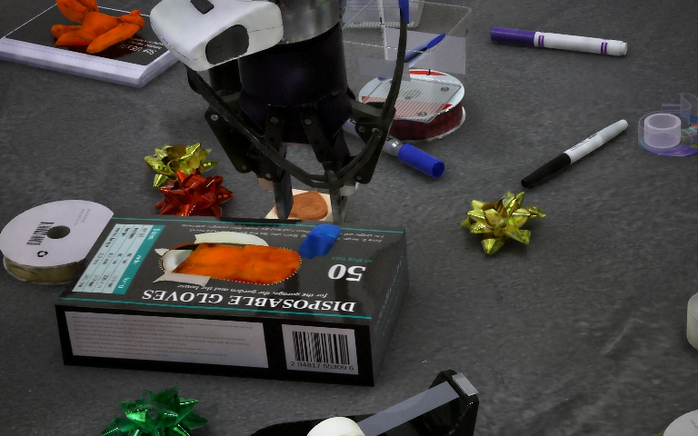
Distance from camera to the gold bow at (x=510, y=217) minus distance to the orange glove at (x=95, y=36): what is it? roughly -0.37 meters
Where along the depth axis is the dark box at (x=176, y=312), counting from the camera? roughly 1.21 meters
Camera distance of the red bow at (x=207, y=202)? roughly 1.41 meters
